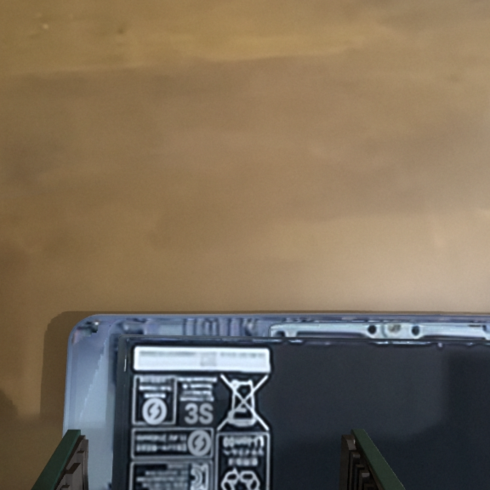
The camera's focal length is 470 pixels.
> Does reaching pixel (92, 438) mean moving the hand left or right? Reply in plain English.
Easy: left.
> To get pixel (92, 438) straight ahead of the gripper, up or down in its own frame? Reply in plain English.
To aim directly at pixel (92, 438), the end effector must shift, in its own frame, down.
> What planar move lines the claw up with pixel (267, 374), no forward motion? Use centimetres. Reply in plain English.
2.2 centimeters right and 1.1 centimeters up to line up with pixel (267, 374).
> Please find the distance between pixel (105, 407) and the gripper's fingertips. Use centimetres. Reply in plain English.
Roughly 5.7 centimeters.
